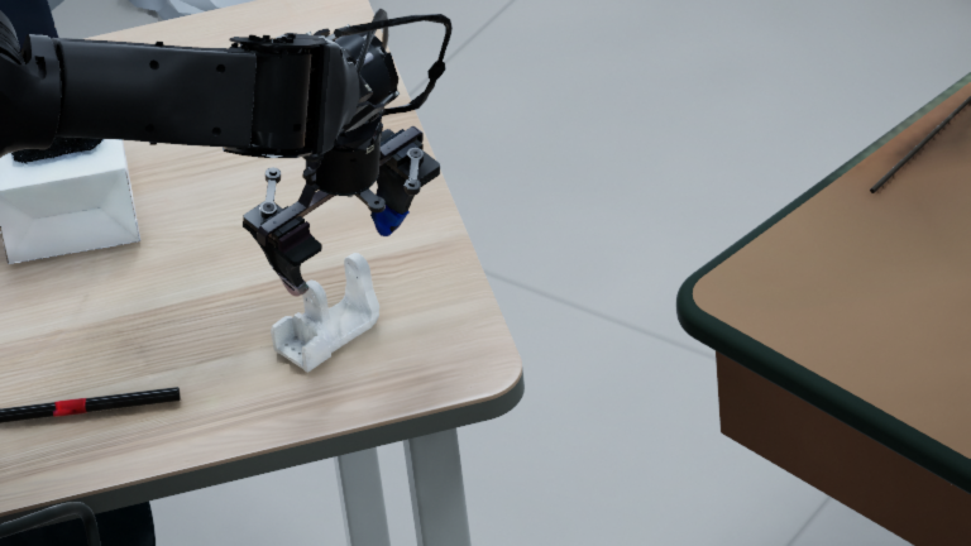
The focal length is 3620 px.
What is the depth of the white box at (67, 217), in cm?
316.8
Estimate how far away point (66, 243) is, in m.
3.017
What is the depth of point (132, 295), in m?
2.977
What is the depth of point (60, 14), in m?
4.568
